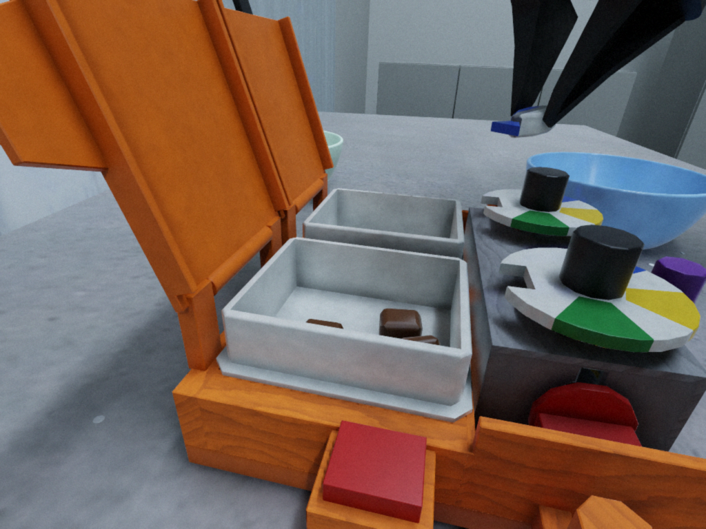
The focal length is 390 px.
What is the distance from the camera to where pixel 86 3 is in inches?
3.69

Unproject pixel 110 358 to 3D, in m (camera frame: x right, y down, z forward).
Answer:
(-0.106, 0.041, 0.172)

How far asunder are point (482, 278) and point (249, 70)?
0.415 feet

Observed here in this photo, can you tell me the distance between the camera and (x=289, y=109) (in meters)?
0.20

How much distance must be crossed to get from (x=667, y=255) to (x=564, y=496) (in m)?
0.27

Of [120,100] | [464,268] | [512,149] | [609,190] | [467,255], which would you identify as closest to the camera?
[120,100]

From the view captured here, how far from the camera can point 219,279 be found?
122 mm

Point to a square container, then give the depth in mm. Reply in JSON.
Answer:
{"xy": [357, 279], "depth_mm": 166}

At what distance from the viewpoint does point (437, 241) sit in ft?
0.55

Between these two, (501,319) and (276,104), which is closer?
(501,319)

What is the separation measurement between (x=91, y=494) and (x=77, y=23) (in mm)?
130

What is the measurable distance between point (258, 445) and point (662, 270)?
15.3 centimetres

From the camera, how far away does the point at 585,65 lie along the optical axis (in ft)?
0.63

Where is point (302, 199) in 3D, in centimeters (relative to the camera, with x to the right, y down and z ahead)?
(-2.5, -3.2, 19.1)

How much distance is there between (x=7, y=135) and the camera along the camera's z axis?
7.3cm

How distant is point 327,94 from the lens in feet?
4.87

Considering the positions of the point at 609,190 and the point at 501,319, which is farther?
the point at 609,190

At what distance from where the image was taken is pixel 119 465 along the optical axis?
12.8 centimetres
